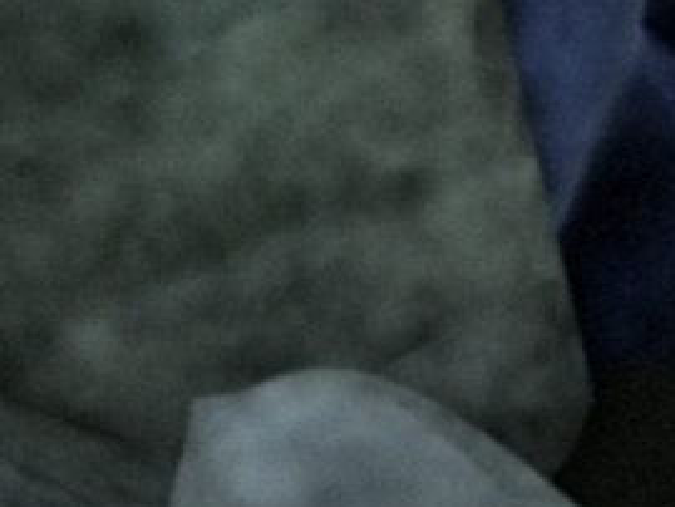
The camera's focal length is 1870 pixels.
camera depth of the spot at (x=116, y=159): 7.2 inches
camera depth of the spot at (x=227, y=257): 7.5 inches
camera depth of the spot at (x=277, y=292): 7.6 inches
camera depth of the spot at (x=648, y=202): 9.0 inches
